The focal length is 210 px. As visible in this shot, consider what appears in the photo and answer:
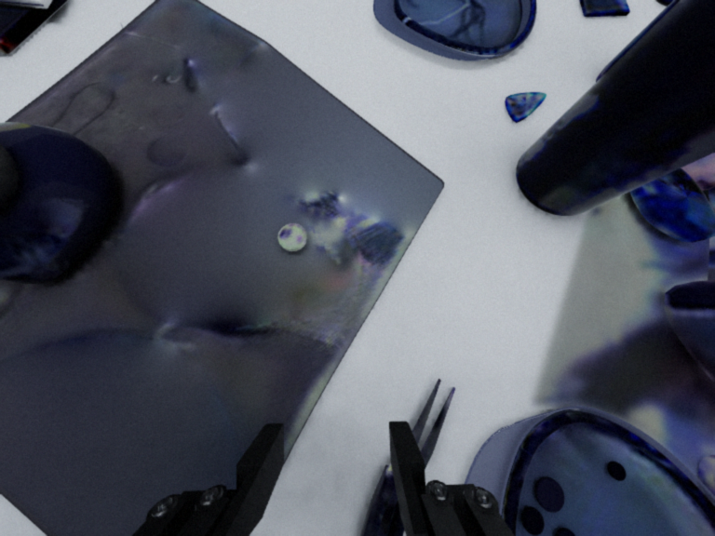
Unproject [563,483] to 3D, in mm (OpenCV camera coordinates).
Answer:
(119, 124, 124)

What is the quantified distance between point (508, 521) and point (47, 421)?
0.269m

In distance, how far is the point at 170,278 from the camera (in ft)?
0.485

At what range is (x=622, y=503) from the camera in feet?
0.400

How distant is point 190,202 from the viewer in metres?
0.162

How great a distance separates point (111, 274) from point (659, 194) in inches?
15.59

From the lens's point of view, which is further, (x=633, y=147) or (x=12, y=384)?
(x=12, y=384)

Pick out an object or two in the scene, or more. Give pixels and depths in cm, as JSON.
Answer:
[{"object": "small disc", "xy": [296, 236], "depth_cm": 15.1}]

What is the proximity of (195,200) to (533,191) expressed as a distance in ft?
0.836

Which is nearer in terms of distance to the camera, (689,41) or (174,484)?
(689,41)

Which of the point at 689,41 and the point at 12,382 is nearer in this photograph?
the point at 689,41

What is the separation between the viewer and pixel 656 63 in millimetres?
92

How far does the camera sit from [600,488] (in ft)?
0.405

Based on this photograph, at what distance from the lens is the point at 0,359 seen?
0.134 m

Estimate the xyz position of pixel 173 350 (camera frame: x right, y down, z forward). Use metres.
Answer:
(-0.118, 0.053, 0.137)

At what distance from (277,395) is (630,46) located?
38.0cm

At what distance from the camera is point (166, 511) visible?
0.051 metres

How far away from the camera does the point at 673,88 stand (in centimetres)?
9.0
